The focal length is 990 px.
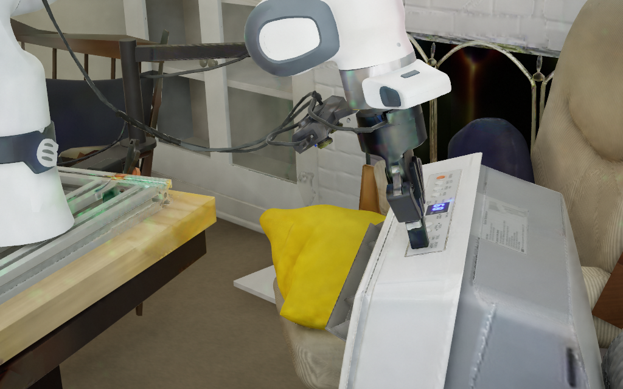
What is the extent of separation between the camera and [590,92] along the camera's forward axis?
1.88m

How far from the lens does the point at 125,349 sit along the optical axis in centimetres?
276.5

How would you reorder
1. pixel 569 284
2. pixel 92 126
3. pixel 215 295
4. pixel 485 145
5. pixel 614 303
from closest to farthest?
pixel 569 284 < pixel 614 303 < pixel 485 145 < pixel 92 126 < pixel 215 295

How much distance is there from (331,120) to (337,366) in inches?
27.28

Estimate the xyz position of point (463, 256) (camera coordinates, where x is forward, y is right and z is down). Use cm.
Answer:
(111.7, 17.1, 7.0)

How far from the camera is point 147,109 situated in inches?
102.74

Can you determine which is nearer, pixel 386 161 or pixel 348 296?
pixel 386 161

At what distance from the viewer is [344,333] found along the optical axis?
118.9 cm

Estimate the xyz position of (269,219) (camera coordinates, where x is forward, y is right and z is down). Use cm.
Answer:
(199.9, -8.4, 5.1)

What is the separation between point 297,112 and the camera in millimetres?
1242

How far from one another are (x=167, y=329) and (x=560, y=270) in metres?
1.85

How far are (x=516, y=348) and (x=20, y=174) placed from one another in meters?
0.65

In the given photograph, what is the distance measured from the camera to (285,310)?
167.1 cm

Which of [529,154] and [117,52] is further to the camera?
[117,52]

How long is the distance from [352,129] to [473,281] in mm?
219

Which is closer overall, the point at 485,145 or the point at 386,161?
the point at 386,161

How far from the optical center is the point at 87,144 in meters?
2.64

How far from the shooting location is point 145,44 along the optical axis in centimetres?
267.8

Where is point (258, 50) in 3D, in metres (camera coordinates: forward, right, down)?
(1.089, -0.058, -0.158)

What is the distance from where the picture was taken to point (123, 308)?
1.37 m

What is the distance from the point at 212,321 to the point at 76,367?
42.4cm

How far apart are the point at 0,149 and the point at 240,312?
69.90 inches

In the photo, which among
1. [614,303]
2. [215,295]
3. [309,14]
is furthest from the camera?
[215,295]
